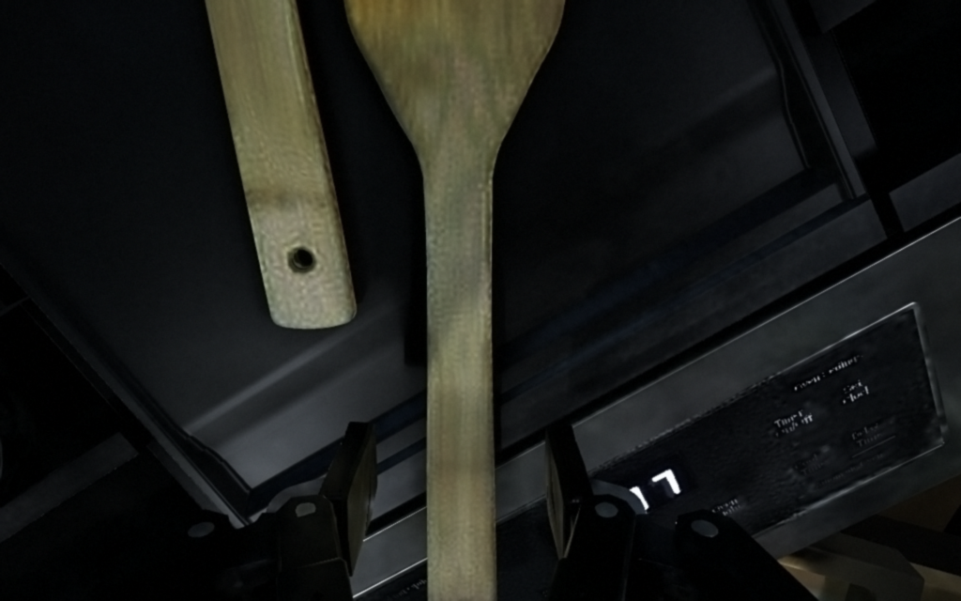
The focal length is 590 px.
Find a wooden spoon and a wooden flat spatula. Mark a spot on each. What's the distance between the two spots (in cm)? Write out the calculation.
Wooden spoon: at (276, 67), depth ≈ 15.7 cm
Wooden flat spatula: at (457, 80), depth ≈ 15.9 cm
Offset in the image plane ≈ 4.8 cm
Depth offset = 15.9 − 15.7 = 0.2 cm
Total distance = √(offset in the image plane² + depth offset²) = √(4.8² + 0.2²) = 4.8 cm
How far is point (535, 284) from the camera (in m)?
0.187
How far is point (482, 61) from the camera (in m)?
0.158
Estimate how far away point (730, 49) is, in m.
0.164
